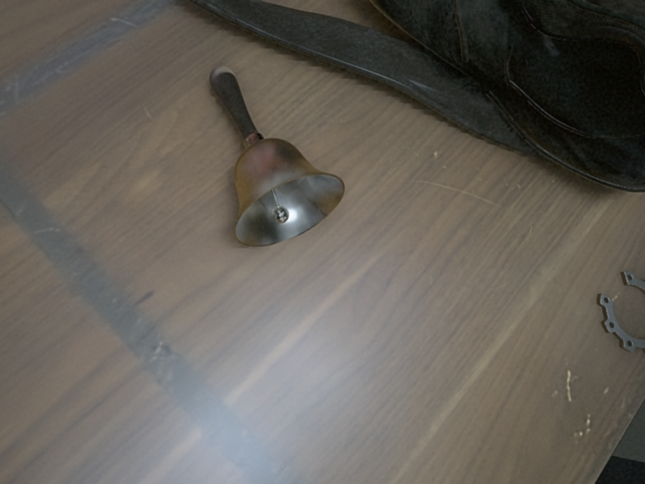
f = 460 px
The metal hand bell at pixel (282,212) and the spot at pixel (97,407) are 160 millimetres apart.
Seen from the camera, the metal hand bell at pixel (282,212) lies at a depth of 301 millimetres.
Of the two, the spot at pixel (80,457) and the spot at pixel (441,416), the one nearest the camera is the spot at pixel (80,457).
The range from the camera to the spot at pixel (101,179) is 295 millimetres.
The spot at pixel (97,407) appears at a camera distance of 261 millimetres.
